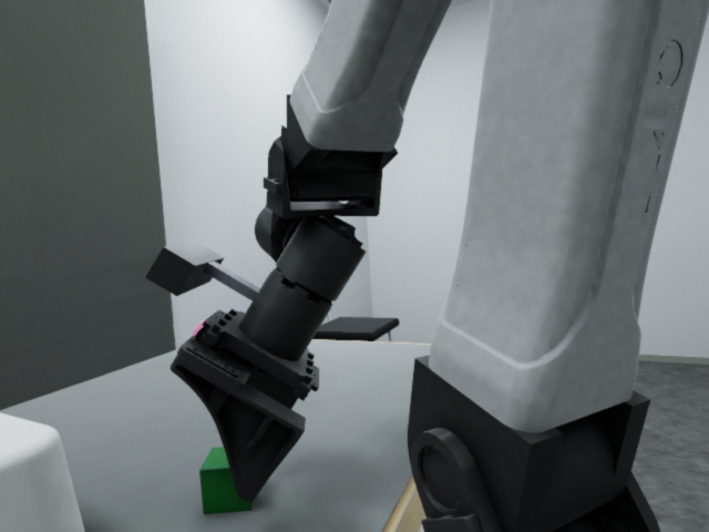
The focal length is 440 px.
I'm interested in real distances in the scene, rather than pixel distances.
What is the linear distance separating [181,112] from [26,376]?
125.4cm

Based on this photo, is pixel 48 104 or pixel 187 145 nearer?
pixel 48 104

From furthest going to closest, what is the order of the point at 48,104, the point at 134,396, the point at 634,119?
the point at 48,104
the point at 134,396
the point at 634,119

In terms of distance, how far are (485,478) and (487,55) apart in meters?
0.150

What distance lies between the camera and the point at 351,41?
0.775 feet

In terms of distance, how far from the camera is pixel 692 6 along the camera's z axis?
0.126 m

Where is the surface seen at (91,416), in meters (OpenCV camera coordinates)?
(-0.355, 0.202, 0.582)

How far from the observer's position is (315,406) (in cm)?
57.4

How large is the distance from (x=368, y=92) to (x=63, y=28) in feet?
5.348

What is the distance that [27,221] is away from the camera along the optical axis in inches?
50.43

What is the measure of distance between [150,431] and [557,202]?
54.0cm

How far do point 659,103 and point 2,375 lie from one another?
156.8 centimetres

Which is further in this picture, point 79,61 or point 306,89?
point 79,61

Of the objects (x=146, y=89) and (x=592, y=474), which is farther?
(x=146, y=89)

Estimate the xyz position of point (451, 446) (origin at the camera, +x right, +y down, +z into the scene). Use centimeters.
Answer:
(3.6, 6.7, 16.5)

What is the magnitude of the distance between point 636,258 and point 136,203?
1.754 m

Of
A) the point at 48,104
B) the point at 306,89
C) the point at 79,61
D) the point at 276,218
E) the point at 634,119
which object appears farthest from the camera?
the point at 79,61

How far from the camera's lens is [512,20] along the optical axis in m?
0.145

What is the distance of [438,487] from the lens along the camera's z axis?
0.175 meters

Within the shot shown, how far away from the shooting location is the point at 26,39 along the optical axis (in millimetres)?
1293

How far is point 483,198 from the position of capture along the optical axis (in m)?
0.162

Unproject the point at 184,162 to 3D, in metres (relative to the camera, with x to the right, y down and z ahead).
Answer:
(-0.776, -0.472, 1.982)

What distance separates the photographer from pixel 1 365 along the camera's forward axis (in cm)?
120.9
